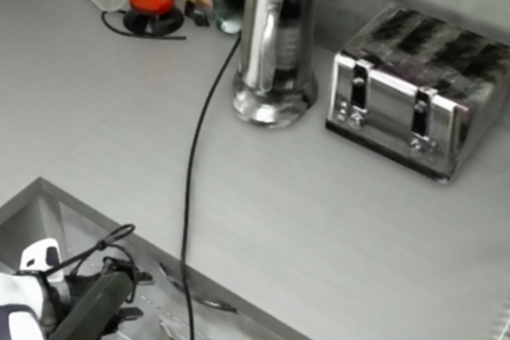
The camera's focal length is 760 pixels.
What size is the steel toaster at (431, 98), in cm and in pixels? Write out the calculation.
Physical span ≈ 31.4 cm
Endpoints: (333, 61), (493, 121)
Apparent span = √((493 - 333)² + (121 - 61)²) = 171 px
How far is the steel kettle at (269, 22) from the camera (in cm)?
140.2
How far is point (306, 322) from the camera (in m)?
1.142
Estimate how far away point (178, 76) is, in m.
1.552
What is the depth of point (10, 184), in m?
1.343
